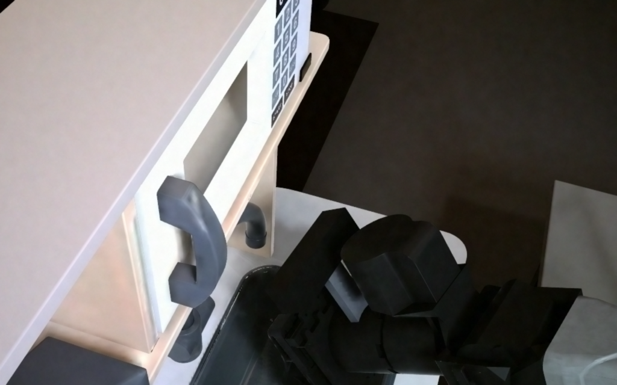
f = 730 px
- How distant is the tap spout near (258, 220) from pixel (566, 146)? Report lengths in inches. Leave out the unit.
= 50.4
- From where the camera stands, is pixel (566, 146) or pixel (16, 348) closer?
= pixel (16, 348)
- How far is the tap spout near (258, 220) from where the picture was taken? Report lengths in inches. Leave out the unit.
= 27.1
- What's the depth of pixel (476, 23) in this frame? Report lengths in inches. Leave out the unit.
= 82.9
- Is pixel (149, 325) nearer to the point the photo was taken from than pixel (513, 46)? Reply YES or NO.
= YES
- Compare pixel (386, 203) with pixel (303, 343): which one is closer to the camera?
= pixel (303, 343)
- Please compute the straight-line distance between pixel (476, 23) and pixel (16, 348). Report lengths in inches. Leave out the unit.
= 79.3
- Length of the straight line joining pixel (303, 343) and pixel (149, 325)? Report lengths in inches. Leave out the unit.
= 7.8
